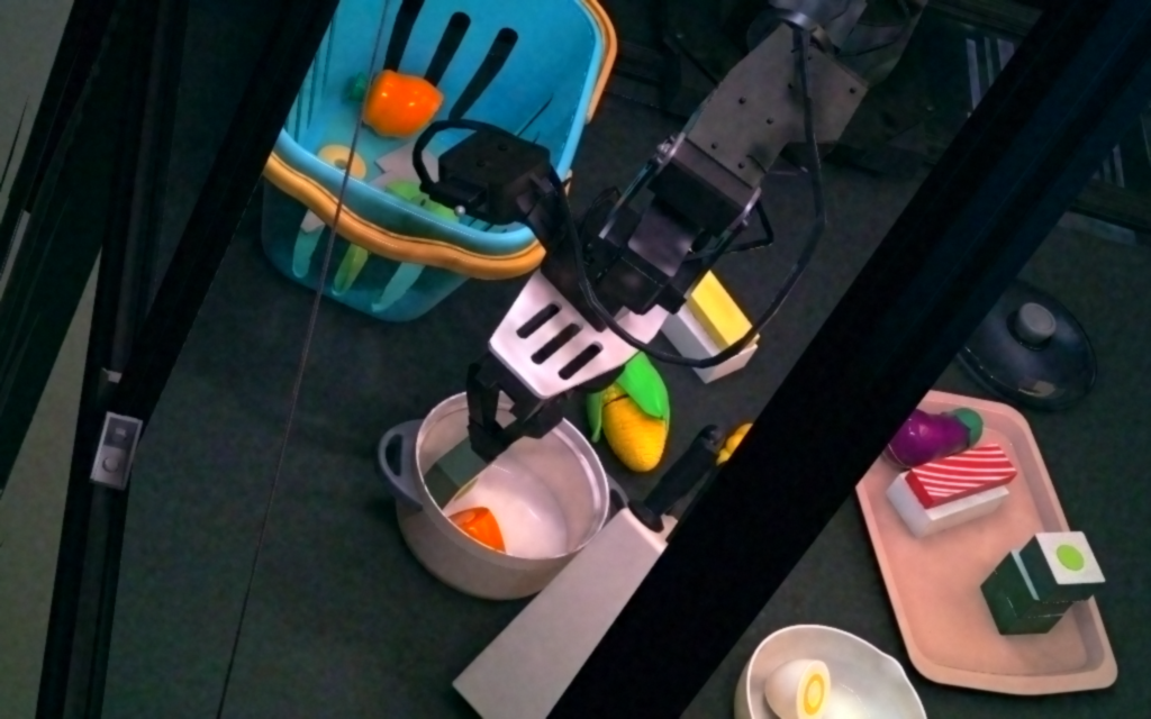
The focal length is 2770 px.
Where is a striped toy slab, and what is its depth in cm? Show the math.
Pixel: (957, 473)
Endpoints: (954, 455), (967, 496)
Apparent size = √((967 − 954)² + (496 − 455)²) = 43 px
Physical size ≈ 2.7 cm
Depth = focal length × physical size ÷ apparent size = 2770 × 2.7 ÷ 43 = 173.9 cm
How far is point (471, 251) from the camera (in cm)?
155.6
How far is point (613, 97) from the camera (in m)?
1.870
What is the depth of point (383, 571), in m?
1.544
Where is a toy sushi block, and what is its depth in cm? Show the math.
Pixel: (1074, 580)
Endpoints: (1046, 532), (1077, 600)
Apparent size = √((1077 − 1046)² + (600 − 532)²) = 75 px
Physical size ≈ 4.5 cm
Depth = focal length × physical size ÷ apparent size = 2770 × 4.5 ÷ 75 = 166.2 cm
